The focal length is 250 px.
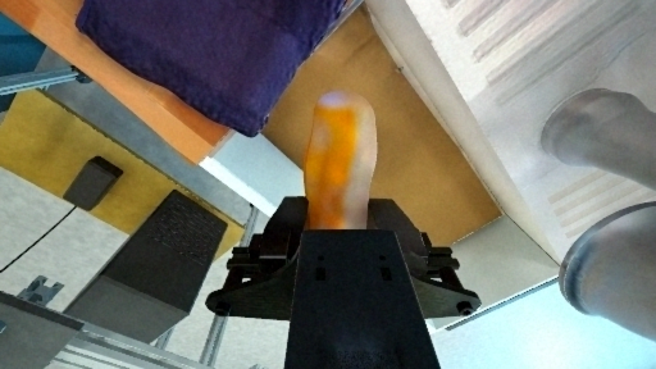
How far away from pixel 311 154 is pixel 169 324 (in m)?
0.53

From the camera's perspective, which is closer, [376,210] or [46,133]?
[376,210]

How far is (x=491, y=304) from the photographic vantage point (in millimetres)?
298

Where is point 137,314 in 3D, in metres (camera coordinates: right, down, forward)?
(-0.338, 0.231, 0.448)

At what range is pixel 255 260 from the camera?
109 millimetres

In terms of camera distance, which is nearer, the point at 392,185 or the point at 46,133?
the point at 392,185

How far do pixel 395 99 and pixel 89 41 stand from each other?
0.775 feet

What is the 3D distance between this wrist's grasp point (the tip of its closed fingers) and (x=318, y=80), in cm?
15.1

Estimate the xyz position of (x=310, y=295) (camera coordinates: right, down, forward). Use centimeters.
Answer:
(-0.4, 2.5, 5.6)

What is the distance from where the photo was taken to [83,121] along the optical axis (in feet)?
1.72

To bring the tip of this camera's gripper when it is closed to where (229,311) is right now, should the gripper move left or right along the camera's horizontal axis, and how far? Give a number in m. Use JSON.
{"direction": "left", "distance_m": 0.043}

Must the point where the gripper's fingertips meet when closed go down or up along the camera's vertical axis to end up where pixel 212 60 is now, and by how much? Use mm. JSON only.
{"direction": "up", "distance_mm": 82}

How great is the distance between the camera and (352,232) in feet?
0.24

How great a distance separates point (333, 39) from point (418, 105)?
0.11 meters

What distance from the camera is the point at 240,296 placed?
92 mm

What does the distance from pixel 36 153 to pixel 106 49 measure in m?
0.67

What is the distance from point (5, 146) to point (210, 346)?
2.033 ft

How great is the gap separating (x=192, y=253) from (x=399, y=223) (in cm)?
54.6

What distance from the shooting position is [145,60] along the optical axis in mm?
140

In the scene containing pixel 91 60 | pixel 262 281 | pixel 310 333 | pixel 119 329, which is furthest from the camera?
pixel 119 329

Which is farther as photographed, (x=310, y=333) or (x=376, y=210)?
(x=376, y=210)

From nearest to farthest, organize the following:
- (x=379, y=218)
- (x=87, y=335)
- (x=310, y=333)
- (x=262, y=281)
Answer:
(x=310, y=333)
(x=262, y=281)
(x=379, y=218)
(x=87, y=335)

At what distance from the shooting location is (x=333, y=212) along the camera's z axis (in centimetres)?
12.6

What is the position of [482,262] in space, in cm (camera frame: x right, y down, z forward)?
(20.6, 10.3, 33.6)

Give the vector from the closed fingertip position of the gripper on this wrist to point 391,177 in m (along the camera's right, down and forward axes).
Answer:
(0.073, -0.021, 0.160)

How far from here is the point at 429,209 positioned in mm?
340

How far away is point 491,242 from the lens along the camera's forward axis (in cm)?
34.4
